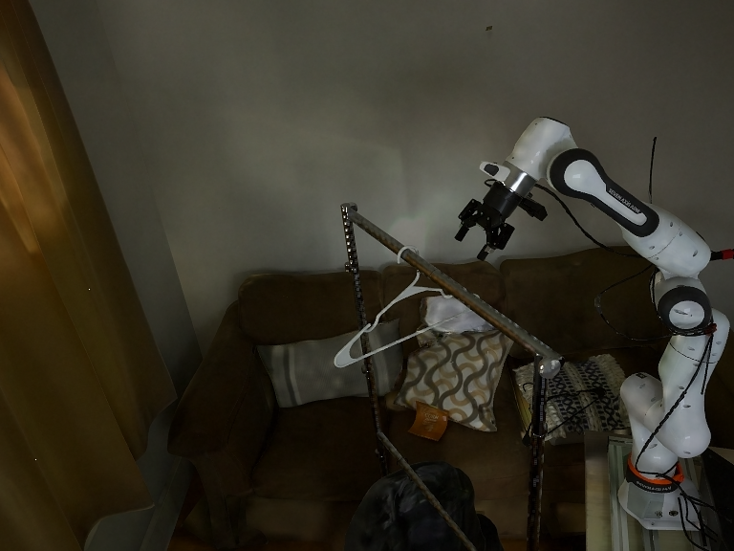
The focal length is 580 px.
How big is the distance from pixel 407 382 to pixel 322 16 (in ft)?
5.029

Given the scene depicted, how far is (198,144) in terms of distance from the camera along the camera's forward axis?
2.615 m

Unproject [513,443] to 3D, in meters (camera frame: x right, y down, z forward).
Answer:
(0.569, 0.651, 2.264)

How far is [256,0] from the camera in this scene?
90.86 inches

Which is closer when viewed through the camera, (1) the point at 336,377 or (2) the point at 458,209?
(1) the point at 336,377

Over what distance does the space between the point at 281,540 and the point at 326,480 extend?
46.1cm

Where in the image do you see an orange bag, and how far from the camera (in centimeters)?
(434, 426), 235.6 centimeters

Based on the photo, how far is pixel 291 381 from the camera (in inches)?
102.34

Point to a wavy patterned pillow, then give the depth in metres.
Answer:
(434,370), 2.406 metres

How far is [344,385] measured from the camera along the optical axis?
258.3cm

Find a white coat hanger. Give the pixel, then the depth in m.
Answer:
(343,360), 1.294 m

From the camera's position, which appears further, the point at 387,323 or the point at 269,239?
the point at 269,239

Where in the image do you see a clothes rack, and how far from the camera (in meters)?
(547, 365), 0.871 meters

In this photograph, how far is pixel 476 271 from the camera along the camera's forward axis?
2684 mm

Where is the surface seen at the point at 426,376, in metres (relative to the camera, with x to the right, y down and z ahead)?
(0.248, 0.418, 2.422)

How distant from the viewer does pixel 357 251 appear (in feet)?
9.431

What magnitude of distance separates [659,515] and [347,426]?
125.2 cm

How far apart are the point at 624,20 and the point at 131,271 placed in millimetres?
2253

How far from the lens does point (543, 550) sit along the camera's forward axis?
2.374 metres

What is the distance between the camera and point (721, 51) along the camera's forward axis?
236.9 centimetres

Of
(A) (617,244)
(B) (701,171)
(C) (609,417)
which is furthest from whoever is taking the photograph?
(A) (617,244)
